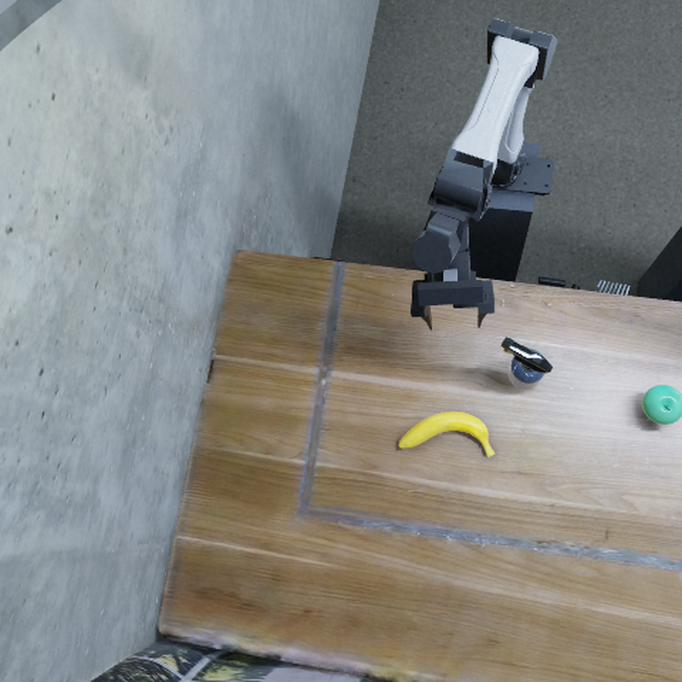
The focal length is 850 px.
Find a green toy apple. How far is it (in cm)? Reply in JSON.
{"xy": [658, 409], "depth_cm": 144.9}
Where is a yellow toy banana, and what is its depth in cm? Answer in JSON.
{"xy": [466, 422], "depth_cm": 152.1}
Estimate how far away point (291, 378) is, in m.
1.60
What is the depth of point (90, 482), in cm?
120.7
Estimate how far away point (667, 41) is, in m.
2.58
